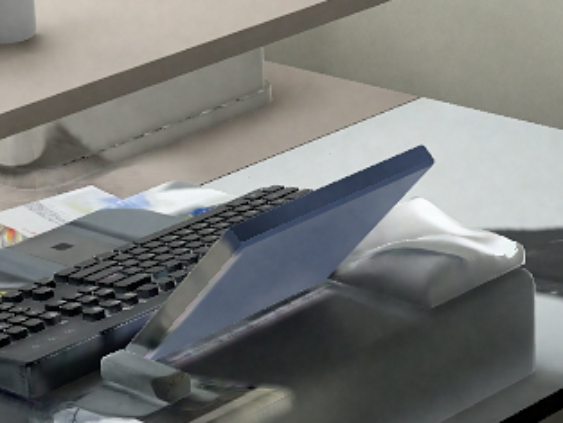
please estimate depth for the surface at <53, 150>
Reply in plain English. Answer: Looking through the camera, the surface at <53, 150> is about 276 cm away.
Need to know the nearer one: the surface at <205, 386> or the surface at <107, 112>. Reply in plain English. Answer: The surface at <205, 386> and the surface at <107, 112> differ in depth, and the closer of them is the surface at <205, 386>.
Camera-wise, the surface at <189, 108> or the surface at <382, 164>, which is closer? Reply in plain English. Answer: In the depth comparison of the surface at <189, 108> and the surface at <382, 164>, the closer one is the surface at <382, 164>.
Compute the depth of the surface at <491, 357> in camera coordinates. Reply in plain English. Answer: From the viewpoint of this photo, the surface at <491, 357> is 221 cm away.
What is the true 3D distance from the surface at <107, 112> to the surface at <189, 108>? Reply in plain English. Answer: The estimated distance from the surface at <189, 108> to the surface at <107, 112> is 13 cm.
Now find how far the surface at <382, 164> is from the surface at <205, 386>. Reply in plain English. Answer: The distance separating the surface at <205, 386> and the surface at <382, 164> is roughly 23 cm.
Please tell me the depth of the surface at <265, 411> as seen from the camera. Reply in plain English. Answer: The picture puts the surface at <265, 411> at a depth of 201 cm.
